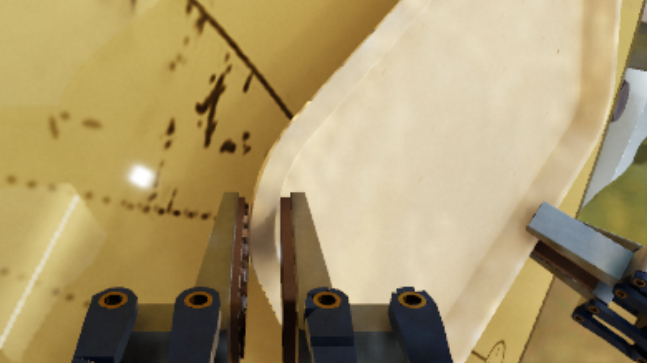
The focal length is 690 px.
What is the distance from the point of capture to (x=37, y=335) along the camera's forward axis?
0.212m

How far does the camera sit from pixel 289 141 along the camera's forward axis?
19.9 centimetres

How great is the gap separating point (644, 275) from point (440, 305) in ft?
0.360

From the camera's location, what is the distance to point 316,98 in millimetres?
206

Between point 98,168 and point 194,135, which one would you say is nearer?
point 98,168

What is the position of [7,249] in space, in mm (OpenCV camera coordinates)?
(-92, 20, 194)

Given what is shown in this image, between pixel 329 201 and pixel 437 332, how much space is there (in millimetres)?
121

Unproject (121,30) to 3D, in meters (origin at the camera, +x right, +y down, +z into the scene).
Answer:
(-0.060, -0.045, 0.204)

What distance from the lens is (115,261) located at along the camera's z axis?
0.229m

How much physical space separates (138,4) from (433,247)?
20.1 centimetres

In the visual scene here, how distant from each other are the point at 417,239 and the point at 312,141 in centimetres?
11.2

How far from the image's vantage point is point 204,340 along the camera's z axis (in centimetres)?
13.5

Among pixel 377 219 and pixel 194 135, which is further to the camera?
pixel 377 219

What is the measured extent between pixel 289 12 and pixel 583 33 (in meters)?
0.242

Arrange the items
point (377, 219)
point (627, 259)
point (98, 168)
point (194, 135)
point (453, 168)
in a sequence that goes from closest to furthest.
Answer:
point (98, 168) < point (194, 135) < point (377, 219) < point (453, 168) < point (627, 259)

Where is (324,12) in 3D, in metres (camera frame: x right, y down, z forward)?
(0.000, -0.067, 0.279)

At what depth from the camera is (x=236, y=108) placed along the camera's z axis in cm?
25.4

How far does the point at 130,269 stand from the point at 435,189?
15.5cm

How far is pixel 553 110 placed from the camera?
436 mm

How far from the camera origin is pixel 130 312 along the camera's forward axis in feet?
0.468

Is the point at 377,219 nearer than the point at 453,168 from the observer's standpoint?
Yes

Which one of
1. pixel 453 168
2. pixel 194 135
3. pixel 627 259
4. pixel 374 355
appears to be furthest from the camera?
pixel 627 259

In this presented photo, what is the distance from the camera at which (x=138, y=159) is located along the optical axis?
0.735ft
